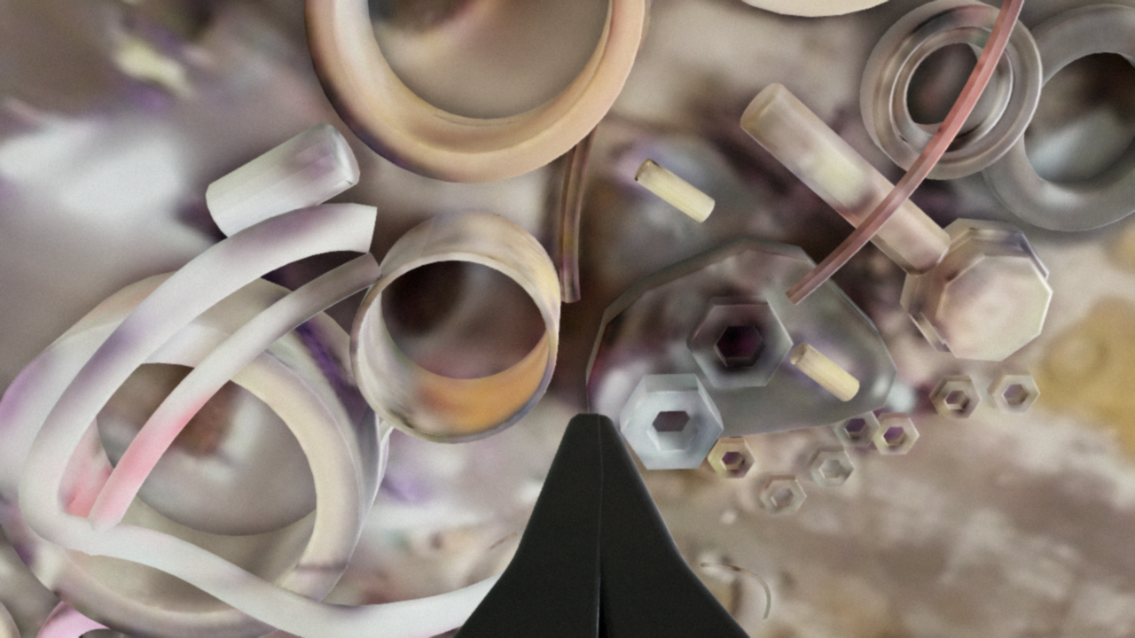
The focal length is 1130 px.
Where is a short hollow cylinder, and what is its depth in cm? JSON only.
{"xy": [372, 362], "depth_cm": 16.8}
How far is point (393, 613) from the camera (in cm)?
17.6
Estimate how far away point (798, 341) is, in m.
0.173
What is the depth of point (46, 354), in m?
0.157
